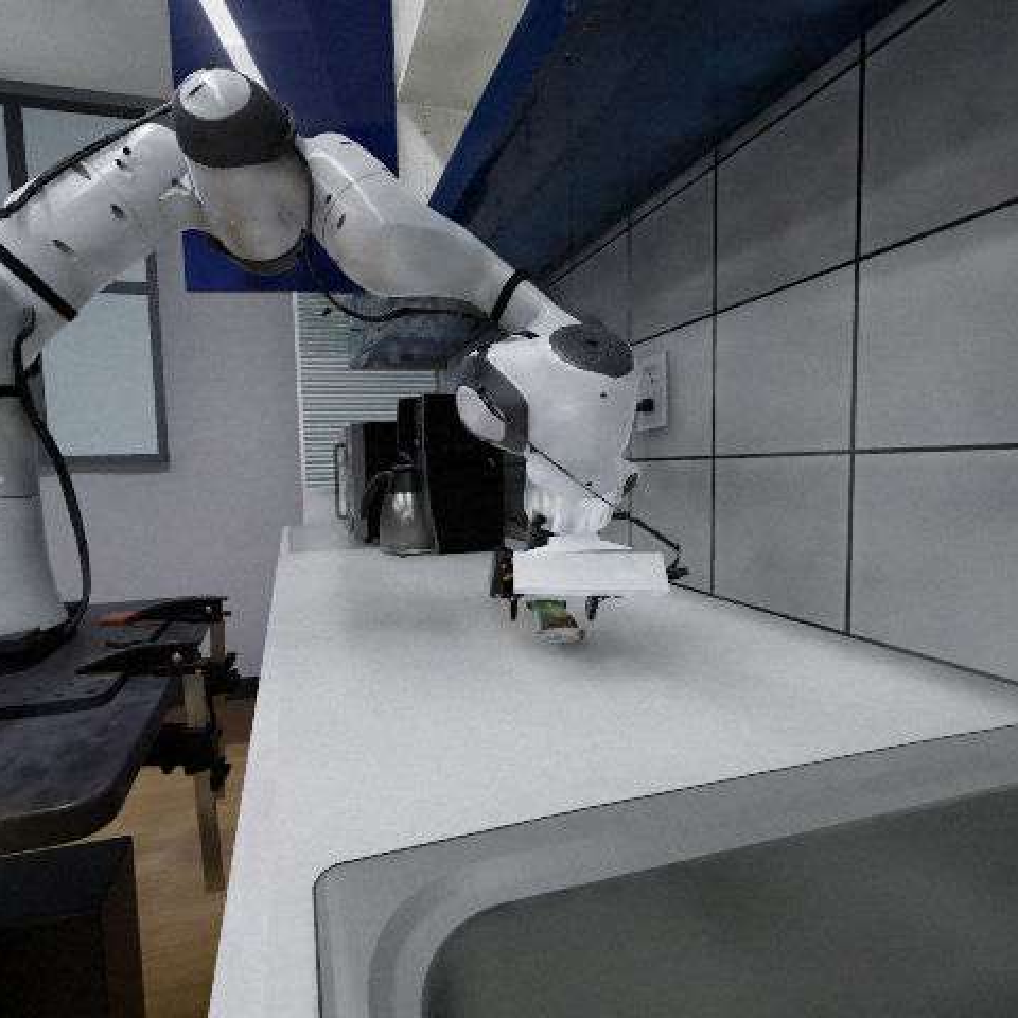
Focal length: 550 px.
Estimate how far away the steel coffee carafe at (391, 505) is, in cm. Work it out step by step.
Physical size ≈ 19.8 cm
Endpoints: (384, 471), (400, 549)
Size in the image = √((400 − 384)² + (549 − 471)²) = 80 px
Distance from the camera = focal length × physical size / size in the image = 550 × 19.8 / 80 = 136.1 cm
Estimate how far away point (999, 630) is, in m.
0.477
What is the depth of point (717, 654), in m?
0.568
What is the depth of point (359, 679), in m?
0.529
